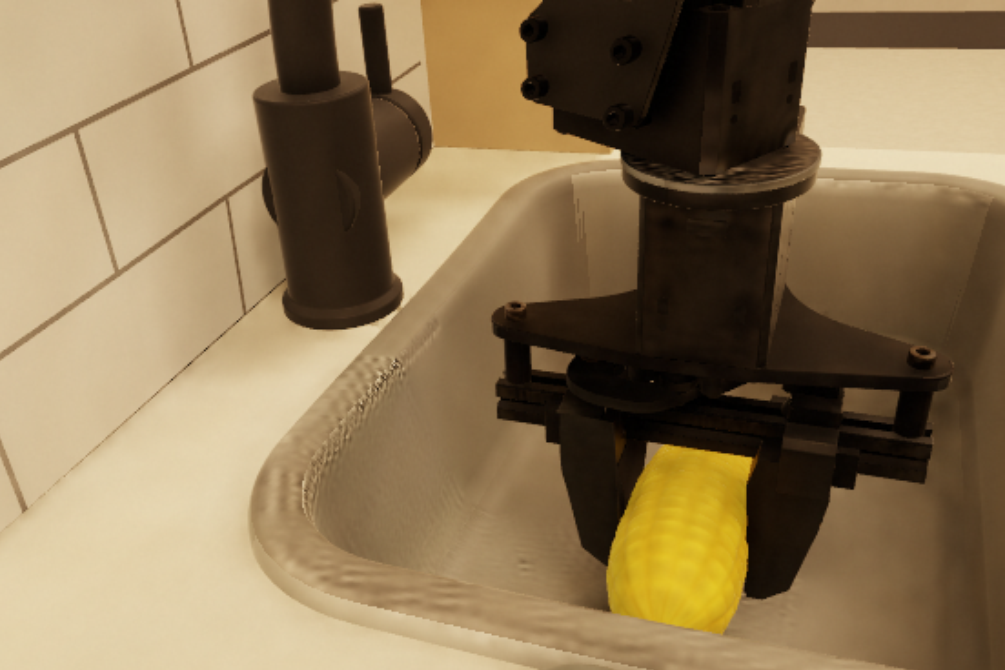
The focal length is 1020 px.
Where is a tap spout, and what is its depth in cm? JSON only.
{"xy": [310, 39], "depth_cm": 25.9}
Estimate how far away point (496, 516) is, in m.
0.313
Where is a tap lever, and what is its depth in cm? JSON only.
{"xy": [377, 62], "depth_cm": 30.3}
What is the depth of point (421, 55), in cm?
39.9
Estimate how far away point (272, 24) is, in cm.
26.0
